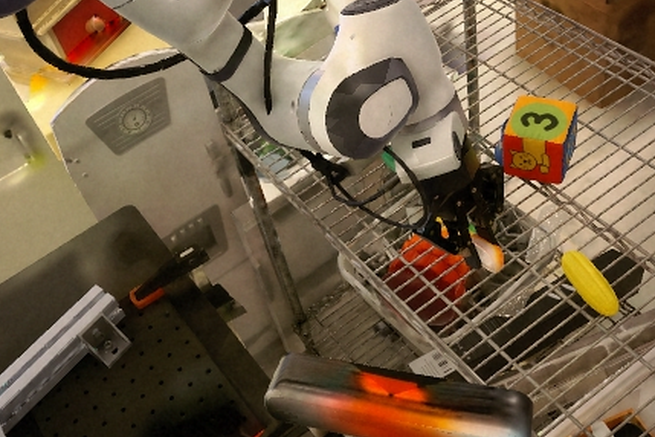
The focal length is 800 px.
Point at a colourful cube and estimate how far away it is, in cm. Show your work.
Location: (550, 124)
Edge pixels: (529, 178), (545, 97)
Apparent size = √((545 − 529)² + (178 − 97)²) = 83 px
Real size ≈ 10.7 cm
Distance from the camera = focal length × real size ÷ apparent size = 800 × 10.7 ÷ 83 = 103.1 cm
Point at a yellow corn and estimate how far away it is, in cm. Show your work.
Location: (587, 289)
Edge pixels: (563, 253), (615, 313)
Apparent size = √((615 − 563)² + (313 − 253)²) = 79 px
Real size ≈ 9.3 cm
Distance from the camera = focal length × real size ÷ apparent size = 800 × 9.3 ÷ 79 = 94.2 cm
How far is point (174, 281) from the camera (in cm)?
102.6
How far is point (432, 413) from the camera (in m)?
0.498
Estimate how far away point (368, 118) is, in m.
0.770
